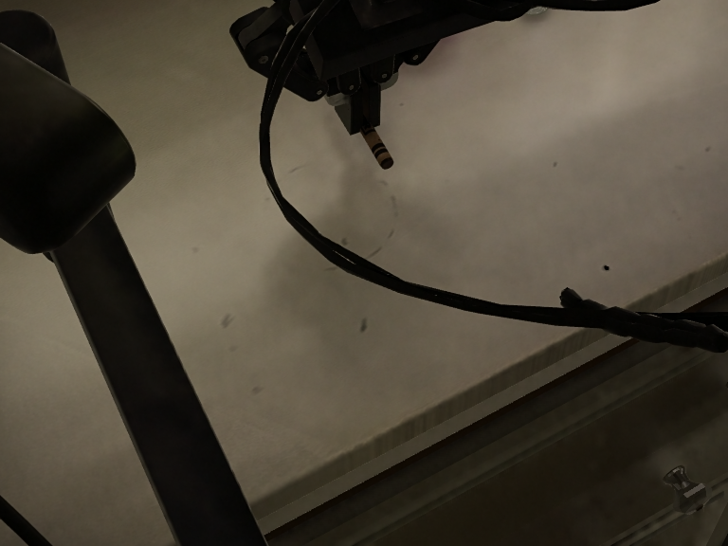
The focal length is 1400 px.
The brown crayon seen at (382, 161) sits 756 mm from the camera.
The depth of pixel (68, 235) is 320 mm.
The distance from the camera to pixel (646, 37) is 847 mm.
Pixel (511, 525) appears at a camera distance of 908 mm.
distance from pixel (511, 525) to the brown crayon seen at (382, 161) is roughly 284 mm
In camera coordinates, pixel (195, 159) has a depth of 802 mm.
Measured from the camera, pixel (442, 149) is 803 mm away.
